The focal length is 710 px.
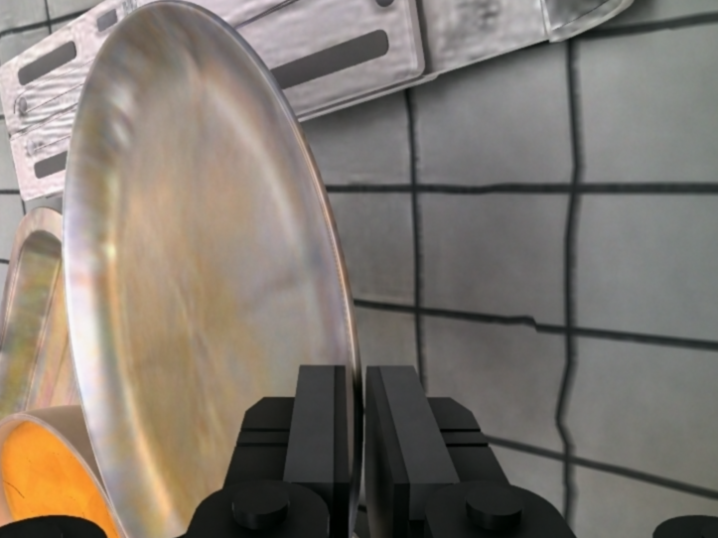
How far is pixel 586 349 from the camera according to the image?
0.196 metres

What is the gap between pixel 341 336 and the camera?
0.114m

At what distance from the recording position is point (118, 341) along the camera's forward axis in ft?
0.676

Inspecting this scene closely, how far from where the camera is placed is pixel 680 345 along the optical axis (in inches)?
7.15

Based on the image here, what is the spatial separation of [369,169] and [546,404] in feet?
0.293

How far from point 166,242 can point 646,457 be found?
0.137m

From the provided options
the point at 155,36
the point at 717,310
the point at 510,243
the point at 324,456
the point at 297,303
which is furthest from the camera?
the point at 510,243

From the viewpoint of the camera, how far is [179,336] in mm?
172

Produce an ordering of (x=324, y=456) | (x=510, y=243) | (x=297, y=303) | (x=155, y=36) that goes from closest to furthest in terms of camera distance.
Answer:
(x=324, y=456) < (x=297, y=303) < (x=155, y=36) < (x=510, y=243)

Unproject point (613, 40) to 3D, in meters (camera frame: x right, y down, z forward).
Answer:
(0.062, -0.056, 0.178)

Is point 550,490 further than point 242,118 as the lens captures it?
Yes

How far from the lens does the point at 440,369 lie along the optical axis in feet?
0.740

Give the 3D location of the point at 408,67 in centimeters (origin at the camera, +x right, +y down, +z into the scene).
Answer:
(1.3, -5.4, 19.3)

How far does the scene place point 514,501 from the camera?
0.063m

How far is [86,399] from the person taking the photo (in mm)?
207

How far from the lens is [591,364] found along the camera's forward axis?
19.6 centimetres

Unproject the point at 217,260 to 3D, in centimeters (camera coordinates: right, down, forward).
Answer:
(-3.0, -0.2, 15.1)

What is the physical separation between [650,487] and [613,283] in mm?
56

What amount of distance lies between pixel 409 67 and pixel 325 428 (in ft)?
0.438

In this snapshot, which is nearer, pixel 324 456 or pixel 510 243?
pixel 324 456

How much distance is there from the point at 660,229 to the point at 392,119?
0.084 meters

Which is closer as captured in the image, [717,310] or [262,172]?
[262,172]

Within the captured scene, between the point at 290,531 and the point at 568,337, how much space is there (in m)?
0.153
